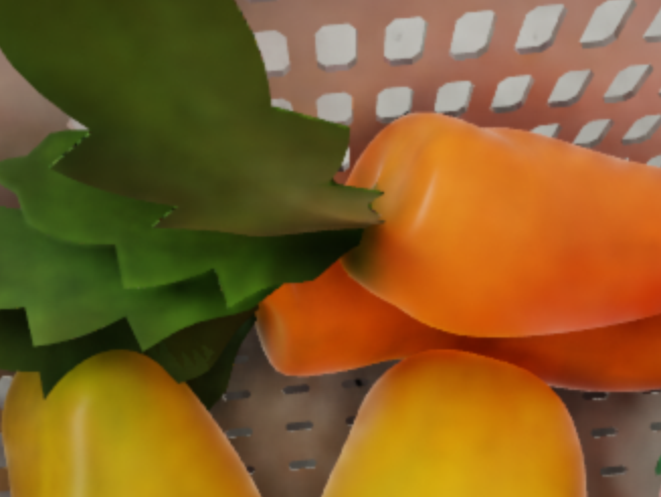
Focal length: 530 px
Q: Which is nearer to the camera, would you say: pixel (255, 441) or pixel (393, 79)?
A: Pixel (393, 79)
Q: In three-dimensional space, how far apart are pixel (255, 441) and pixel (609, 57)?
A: Approximately 113 mm
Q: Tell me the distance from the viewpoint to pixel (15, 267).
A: Approximately 77 mm
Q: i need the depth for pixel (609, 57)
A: Approximately 87 mm
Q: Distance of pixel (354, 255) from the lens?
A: Approximately 83 mm
